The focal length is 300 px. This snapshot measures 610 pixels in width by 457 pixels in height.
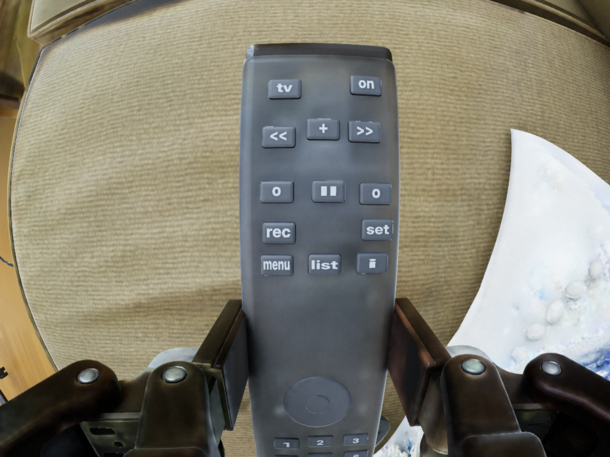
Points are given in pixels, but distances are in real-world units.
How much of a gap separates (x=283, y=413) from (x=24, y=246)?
0.835 feet

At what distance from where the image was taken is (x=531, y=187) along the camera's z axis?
0.171 meters

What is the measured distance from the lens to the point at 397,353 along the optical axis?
0.077 m

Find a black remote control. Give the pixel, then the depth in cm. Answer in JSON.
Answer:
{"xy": [296, 301], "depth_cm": 8.1}

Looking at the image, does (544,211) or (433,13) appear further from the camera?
(433,13)

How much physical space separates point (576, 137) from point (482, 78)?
0.411ft

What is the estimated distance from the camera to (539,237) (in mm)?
153

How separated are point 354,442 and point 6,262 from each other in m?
0.583

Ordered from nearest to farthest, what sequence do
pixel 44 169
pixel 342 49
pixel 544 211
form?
pixel 342 49
pixel 544 211
pixel 44 169

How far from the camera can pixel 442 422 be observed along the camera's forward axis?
0.048 m

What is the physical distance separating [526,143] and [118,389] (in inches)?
10.58

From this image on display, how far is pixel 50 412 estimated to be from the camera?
32 mm

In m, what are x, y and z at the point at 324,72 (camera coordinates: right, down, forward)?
(0.005, -0.043, 0.075)

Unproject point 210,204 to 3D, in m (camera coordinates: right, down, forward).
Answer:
(-0.066, -0.017, 0.203)

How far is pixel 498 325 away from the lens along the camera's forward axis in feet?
0.541

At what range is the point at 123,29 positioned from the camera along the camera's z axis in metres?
0.189

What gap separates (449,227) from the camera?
8.35 inches

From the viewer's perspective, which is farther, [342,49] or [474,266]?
[474,266]
